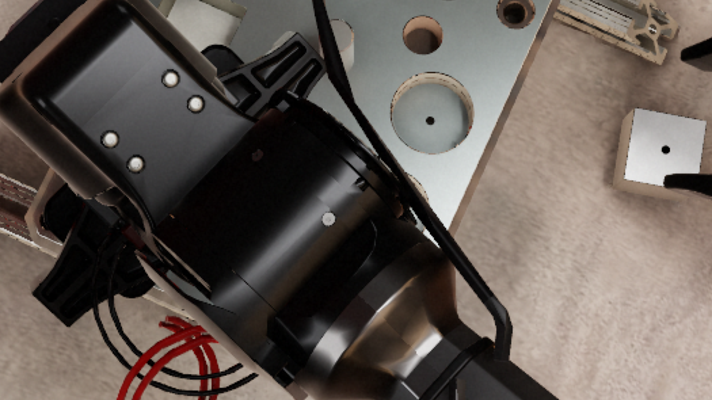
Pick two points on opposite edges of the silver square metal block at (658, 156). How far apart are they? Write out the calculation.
Physical size ≈ 4.5 cm
Edge pixels: (651, 196), (667, 114)
Size in pixels = √((667 - 651)² + (196 - 114)²) = 84 px
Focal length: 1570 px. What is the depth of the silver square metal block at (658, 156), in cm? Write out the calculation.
Depth = focal length · physical size / size in pixels = 1570 · 4.5 / 84 = 84.1 cm
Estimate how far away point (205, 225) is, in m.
0.440
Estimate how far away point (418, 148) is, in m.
0.770
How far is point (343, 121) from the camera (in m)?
0.751
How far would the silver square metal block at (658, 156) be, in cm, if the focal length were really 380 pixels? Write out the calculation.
Depth = focal length · physical size / size in pixels = 380 · 4.5 / 84 = 20.4 cm
